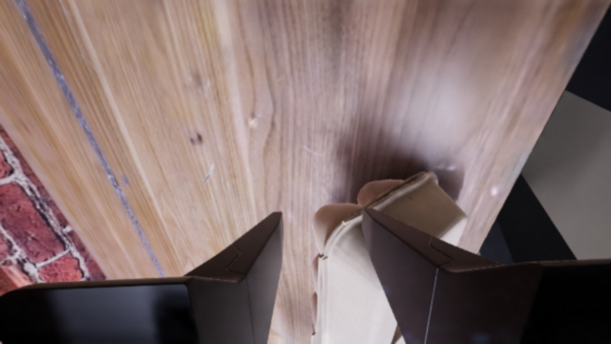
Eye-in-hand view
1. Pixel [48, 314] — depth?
35 millimetres
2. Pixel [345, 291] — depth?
136 millimetres
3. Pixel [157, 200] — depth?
356 millimetres
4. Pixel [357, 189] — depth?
215 millimetres
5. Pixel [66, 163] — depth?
410 millimetres
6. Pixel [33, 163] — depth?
463 millimetres
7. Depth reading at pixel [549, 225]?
671 millimetres
